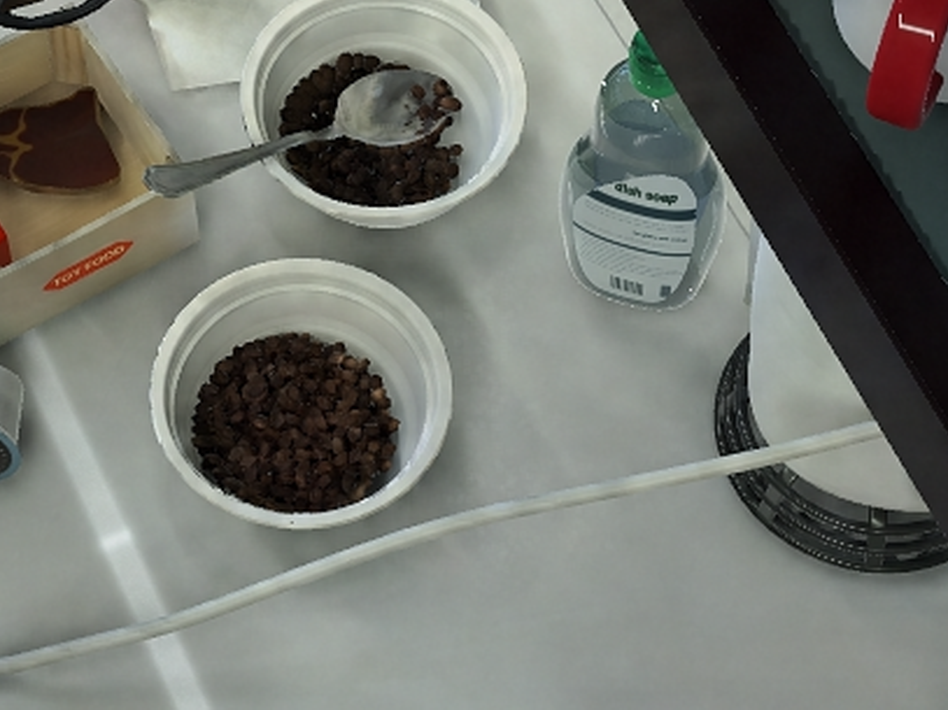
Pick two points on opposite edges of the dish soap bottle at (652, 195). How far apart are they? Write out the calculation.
Actual size ≈ 9.0 cm
Edge pixels: (568, 156), (724, 229)
Size in pixels = √((724 - 568)² + (229 - 156)²) = 172 px
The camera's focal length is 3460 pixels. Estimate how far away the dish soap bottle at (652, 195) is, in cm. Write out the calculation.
Distance from the camera = focal length · actual size / size in pixels = 3460 · 9.0 / 172 = 181.0 cm
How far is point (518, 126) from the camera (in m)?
1.863
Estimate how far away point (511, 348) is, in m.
1.854
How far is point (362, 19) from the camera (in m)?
1.923
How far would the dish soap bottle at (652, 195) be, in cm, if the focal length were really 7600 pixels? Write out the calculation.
Distance from the camera = focal length · actual size / size in pixels = 7600 · 9.0 / 172 = 397.7 cm
